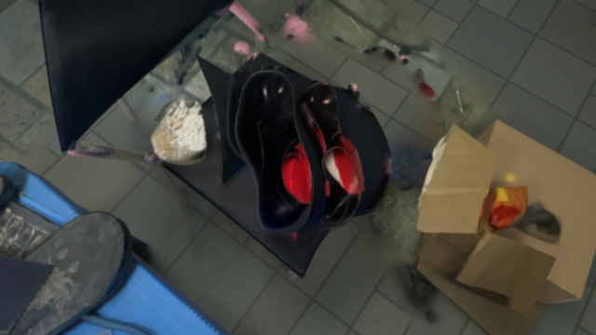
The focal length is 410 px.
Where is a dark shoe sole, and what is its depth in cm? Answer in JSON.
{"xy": [80, 248], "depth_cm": 43.4}
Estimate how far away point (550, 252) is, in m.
0.82
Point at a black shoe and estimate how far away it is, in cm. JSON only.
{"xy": [276, 173], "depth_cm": 61.3}
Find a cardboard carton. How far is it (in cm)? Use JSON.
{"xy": [502, 270], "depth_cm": 73.6}
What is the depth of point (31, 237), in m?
0.45
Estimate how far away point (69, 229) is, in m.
0.44
